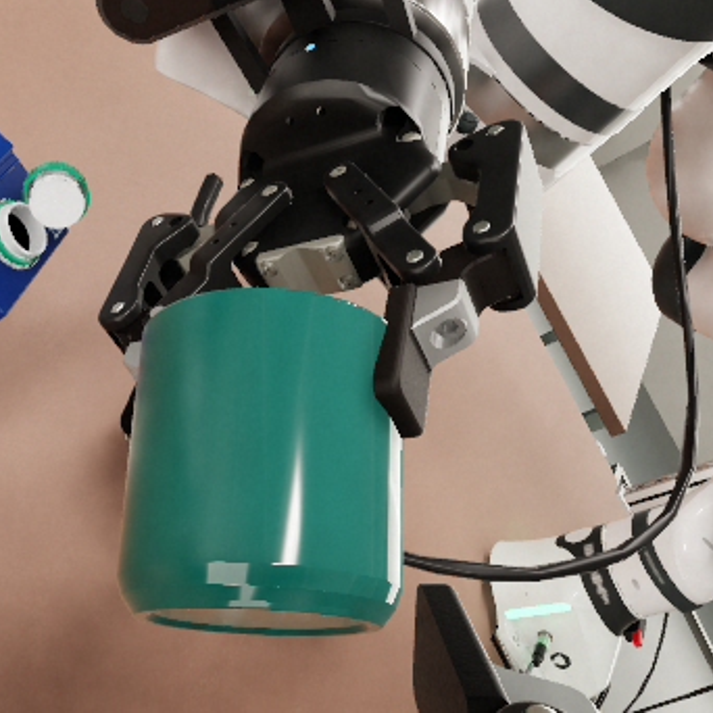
(1) Would you mind estimating how wide the green mug is? Answer in m. Leave out the unit.
Solution: 0.067
(2) What's the distance to the green mug from the camera position? Answer in m. Leave out the unit.
Solution: 0.181
